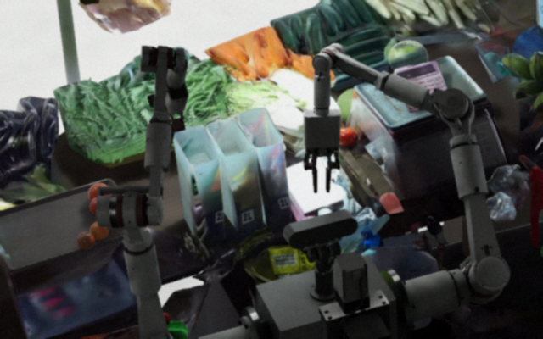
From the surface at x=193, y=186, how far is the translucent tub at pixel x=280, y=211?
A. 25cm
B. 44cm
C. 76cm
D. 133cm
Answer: A.
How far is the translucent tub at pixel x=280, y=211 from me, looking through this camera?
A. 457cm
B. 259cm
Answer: A.
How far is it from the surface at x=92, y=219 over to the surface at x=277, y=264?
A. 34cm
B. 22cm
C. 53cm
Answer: C.
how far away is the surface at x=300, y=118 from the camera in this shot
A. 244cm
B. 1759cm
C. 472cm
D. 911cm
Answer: C.
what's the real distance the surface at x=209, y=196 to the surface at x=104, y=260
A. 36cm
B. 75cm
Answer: A.
